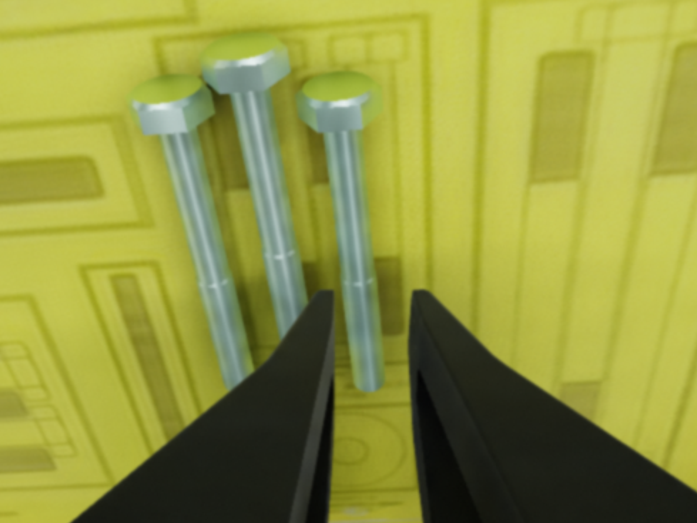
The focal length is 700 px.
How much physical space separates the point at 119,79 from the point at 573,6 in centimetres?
8.1

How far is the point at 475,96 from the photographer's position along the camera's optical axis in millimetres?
127

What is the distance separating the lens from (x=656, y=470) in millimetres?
65

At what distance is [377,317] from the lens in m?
0.150

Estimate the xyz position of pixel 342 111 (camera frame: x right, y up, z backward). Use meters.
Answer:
(-0.001, 0.025, -0.115)

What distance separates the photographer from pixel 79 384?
0.171 m

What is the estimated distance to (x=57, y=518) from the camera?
0.667ft

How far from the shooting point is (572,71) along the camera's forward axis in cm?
12.5

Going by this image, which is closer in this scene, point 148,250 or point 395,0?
point 395,0

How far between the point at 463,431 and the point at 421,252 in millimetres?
71

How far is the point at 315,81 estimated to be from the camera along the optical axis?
121 millimetres

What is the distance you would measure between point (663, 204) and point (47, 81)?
4.75 inches

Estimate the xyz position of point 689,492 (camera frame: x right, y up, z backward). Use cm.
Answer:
(3.0, -2.0, -6.1)

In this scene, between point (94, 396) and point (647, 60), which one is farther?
point (94, 396)

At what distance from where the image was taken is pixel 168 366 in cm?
16.8

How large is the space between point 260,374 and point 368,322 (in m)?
0.065

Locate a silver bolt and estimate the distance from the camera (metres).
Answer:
(221, 67), 0.111 metres
